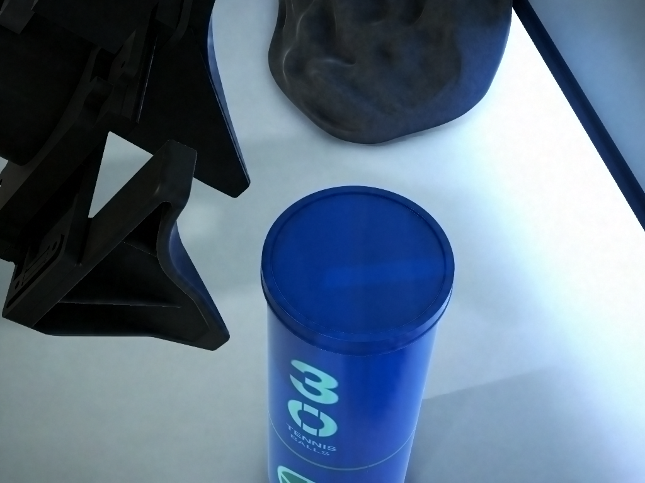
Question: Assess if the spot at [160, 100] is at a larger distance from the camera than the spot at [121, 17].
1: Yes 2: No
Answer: 1

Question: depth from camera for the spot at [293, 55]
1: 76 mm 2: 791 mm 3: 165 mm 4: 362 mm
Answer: 2

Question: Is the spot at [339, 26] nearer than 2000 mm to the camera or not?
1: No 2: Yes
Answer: 2

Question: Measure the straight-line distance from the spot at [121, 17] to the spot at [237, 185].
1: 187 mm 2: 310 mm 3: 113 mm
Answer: 1

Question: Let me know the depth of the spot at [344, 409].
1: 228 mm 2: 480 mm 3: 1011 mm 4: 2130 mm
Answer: 2

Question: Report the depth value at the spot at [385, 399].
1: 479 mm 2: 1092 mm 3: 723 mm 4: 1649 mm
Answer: 1

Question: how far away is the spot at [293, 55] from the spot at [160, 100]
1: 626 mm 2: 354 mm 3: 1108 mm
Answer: 2

